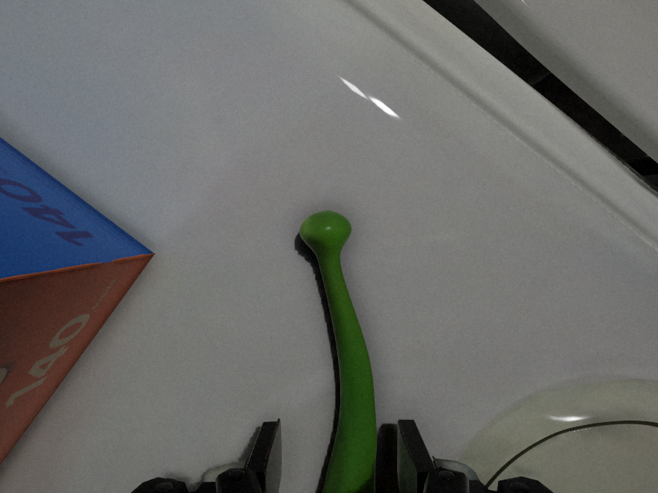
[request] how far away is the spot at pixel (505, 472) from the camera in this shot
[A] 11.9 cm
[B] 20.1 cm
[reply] B
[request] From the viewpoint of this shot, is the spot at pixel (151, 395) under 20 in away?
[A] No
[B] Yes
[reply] B
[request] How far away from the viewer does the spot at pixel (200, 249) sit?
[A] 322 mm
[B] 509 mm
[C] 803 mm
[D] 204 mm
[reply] D
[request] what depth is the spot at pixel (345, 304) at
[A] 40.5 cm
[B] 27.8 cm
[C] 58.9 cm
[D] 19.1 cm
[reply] D
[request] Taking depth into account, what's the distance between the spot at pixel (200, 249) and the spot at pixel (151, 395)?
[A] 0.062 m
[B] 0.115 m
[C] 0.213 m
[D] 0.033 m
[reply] A
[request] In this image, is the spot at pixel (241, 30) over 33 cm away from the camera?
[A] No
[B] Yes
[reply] A
